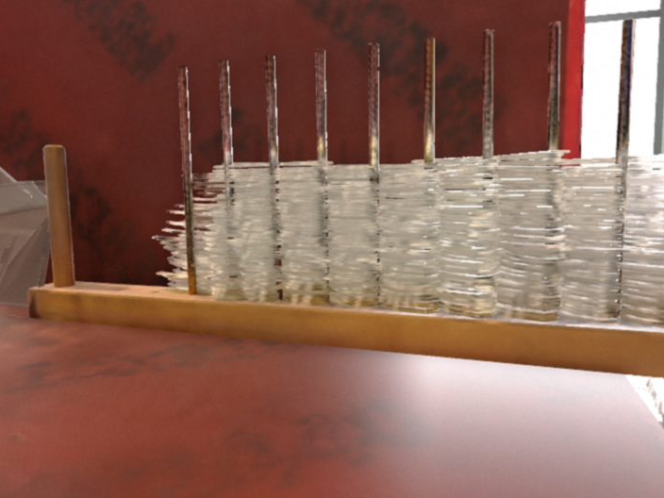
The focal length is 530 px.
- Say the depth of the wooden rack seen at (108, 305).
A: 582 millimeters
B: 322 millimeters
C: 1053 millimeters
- B
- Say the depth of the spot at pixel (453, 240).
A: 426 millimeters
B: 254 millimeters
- B
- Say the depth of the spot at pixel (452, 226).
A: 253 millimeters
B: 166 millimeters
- A
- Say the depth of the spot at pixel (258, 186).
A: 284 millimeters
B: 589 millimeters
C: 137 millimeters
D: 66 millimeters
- A
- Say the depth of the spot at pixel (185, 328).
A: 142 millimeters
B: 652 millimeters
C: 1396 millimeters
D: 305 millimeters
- D
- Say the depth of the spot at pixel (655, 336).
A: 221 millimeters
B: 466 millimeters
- A
